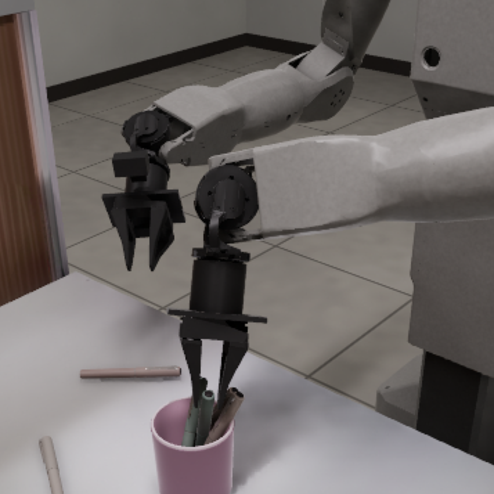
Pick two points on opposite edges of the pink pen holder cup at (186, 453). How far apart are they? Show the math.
Actual span ~ 8.4 cm
Endpoints: (154, 453), (232, 453)
Apparent span = 232 - 154 = 78 px
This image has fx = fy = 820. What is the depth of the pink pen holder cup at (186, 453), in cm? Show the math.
Distance from the camera = focal length * actual span / apparent span = 820 * 8.4 / 78 = 88.3 cm
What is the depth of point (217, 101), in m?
1.22
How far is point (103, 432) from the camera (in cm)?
103.1
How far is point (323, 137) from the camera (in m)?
0.79
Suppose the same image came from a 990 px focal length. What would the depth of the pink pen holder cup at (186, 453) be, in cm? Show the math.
Distance from the camera = focal length * actual span / apparent span = 990 * 8.4 / 78 = 106.6 cm
